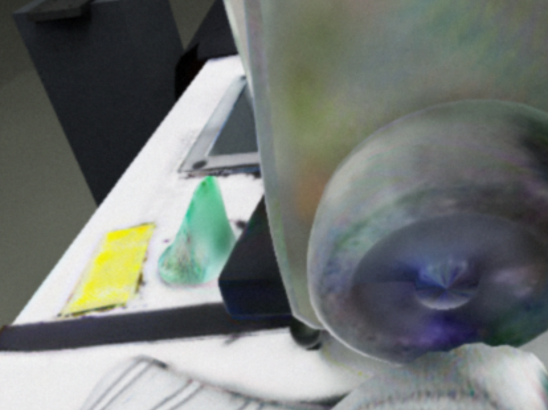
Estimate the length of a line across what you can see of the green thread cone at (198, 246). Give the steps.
True size: about 4.1 cm
Endpoints: (179, 285), (223, 201)
Apparent size = sqrt((223 - 179)^2 + (285 - 201)^2) = 95 px
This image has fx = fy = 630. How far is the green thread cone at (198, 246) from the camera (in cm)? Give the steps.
Distance from the camera = focal length * true size / apparent size = 630 * 4.1 / 95 = 27.2 cm
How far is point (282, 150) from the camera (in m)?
0.169
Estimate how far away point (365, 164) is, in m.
0.155
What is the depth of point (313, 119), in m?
0.164
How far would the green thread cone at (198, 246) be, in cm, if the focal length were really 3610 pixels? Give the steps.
Distance from the camera = focal length * true size / apparent size = 3610 * 4.1 / 95 = 155.8 cm
